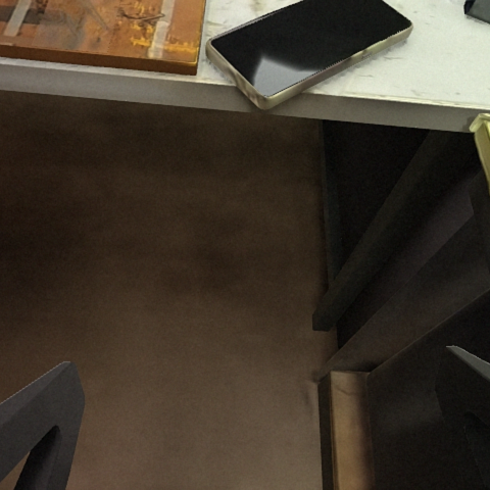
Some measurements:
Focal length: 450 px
Relative to the end effector, the black phone at pixel (282, 39) falls on the right.
In the camera picture, the jaws need to travel toward the black phone at pixel (282, 39) by going up.
The planar move that aligns the end effector with the surface at (360, 6) is 95 millimetres to the right and 80 millimetres up.
The lateral shift required before the jaws line up with the surface at (146, 51) is 74 millimetres to the left.
In this image, the surface at (399, 32) sits on the gripper's right.
